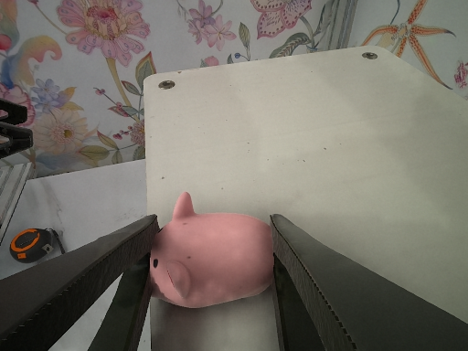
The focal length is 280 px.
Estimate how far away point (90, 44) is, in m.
0.526
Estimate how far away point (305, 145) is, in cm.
14.6
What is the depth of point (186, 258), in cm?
8.1
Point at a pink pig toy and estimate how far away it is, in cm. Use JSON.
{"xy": [185, 268], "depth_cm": 7.8}
